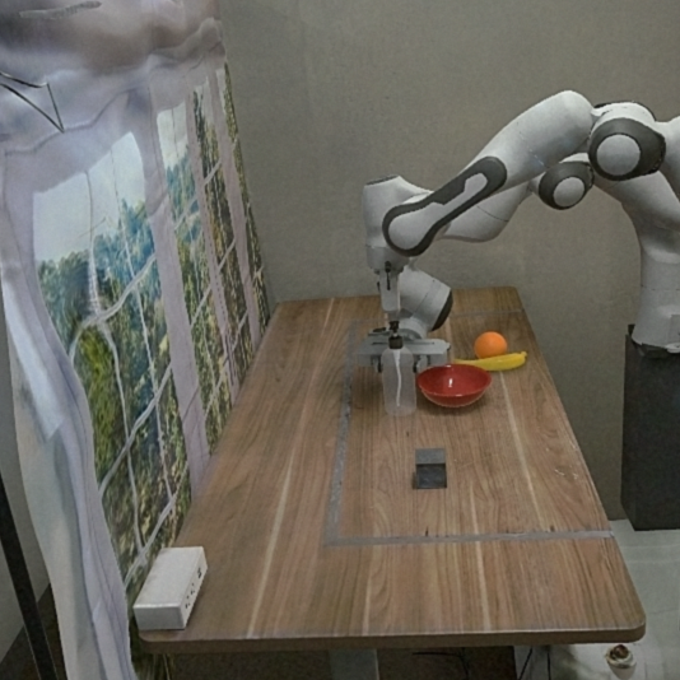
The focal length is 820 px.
Which lies at a shorter distance from the camera: the white power outlet box @ (x=175, y=592) or the red dish @ (x=448, y=380)?
Answer:
the white power outlet box
Which is the more faraway one, the surface at (x=308, y=248) or the surface at (x=525, y=507)?
Answer:
the surface at (x=308, y=248)
Of the two, the dark grey cube @ (x=425, y=466) and the banana @ (x=499, y=362), which one is farther back?
Answer:
the banana
Checking: how far is the dispenser bottle @ (x=395, y=361) from my camera right now?
Answer:
about 1.7 m
What's the distance from my viewpoint to the surface at (x=131, y=37)?
Answer:
about 1.3 m
What's the range from the camera to the surface at (x=599, y=298)?
Answer:
about 2.5 m
